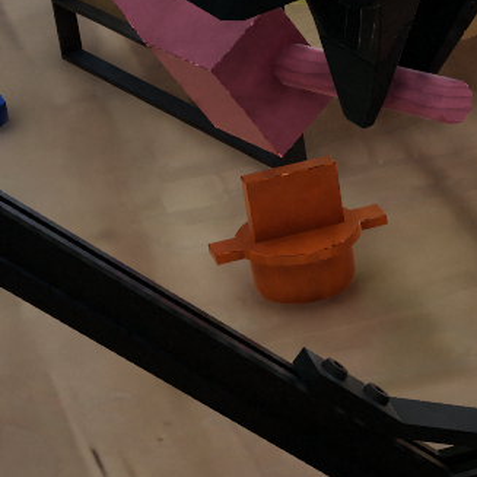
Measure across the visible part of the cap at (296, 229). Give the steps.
Actual size ≈ 5.5 cm
Edge pixels: (258, 292), (336, 163)
Apparent size = sqrt((336 - 258)^2 + (292 - 163)^2) = 151 px
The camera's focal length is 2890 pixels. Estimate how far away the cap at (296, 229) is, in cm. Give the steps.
Depth = focal length * actual size / apparent size = 2890 * 5.5 / 151 = 105.3 cm
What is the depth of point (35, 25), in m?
1.37
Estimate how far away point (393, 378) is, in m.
0.98
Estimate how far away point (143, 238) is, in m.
1.12
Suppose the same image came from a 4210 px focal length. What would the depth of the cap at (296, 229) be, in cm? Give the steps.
Depth = focal length * actual size / apparent size = 4210 * 5.5 / 151 = 153.3 cm
